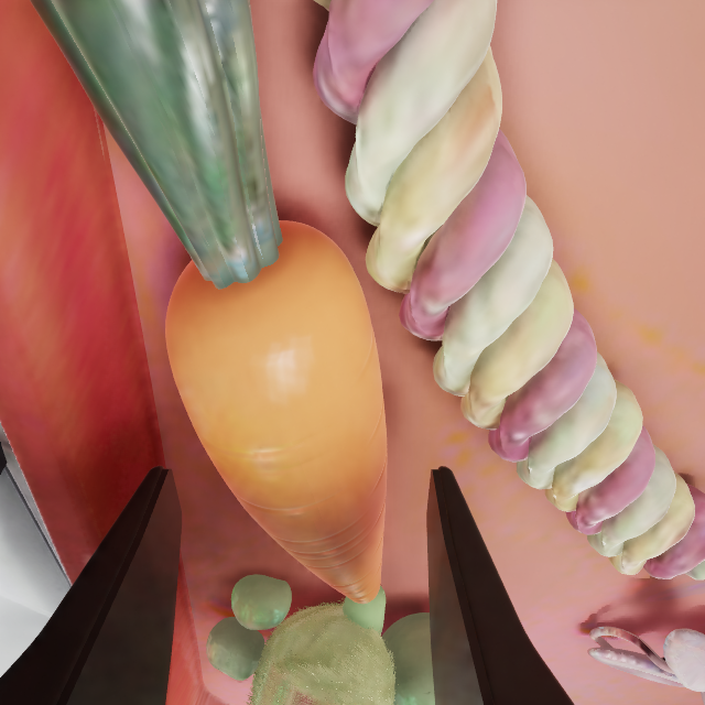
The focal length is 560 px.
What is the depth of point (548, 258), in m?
0.070
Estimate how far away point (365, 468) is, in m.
0.080
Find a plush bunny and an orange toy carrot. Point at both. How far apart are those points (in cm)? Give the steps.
Plush bunny: pixel (690, 673), depth ≈ 14.3 cm
Orange toy carrot: pixel (307, 359), depth ≈ 6.2 cm
Offset in the image plane ≈ 12.1 cm
Depth offset = 14.3 − 6.2 = 8.1 cm
Total distance = √(offset in the image plane² + depth offset²) = √(12.1² + 8.1²) = 14.6 cm
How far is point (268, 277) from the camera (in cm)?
6.2
